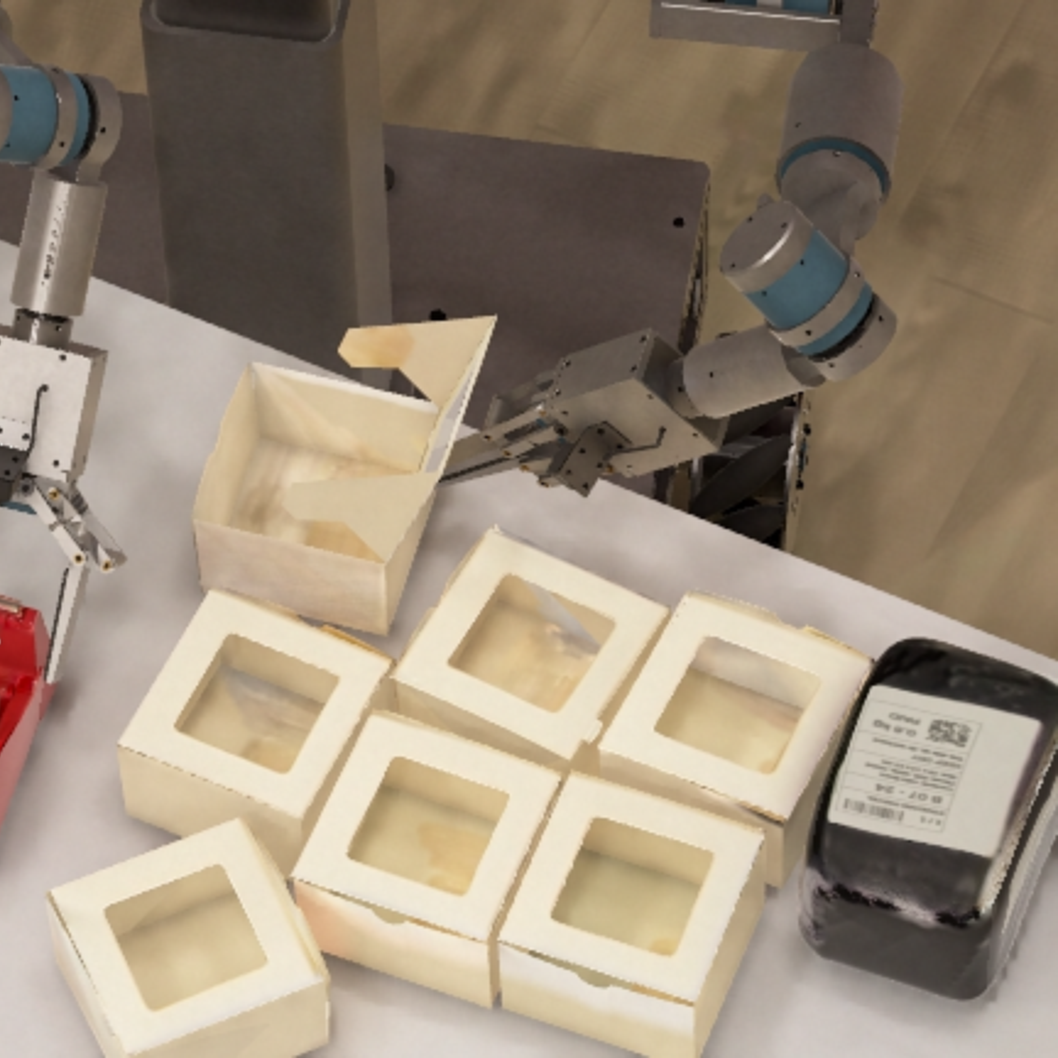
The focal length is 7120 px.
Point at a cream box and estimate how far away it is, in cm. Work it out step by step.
Location: (241, 983)
Edge pixels: (81, 1008), (306, 921)
Size in the image = √((306 - 81)² + (1008 - 921)²) = 241 px
Real size ≈ 15.3 cm
Depth = focal length × real size / size in the image = 7120 × 15.3 / 241 = 452.0 cm
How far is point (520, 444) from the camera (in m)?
4.505
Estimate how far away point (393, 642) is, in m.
4.606
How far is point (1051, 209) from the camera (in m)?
5.806
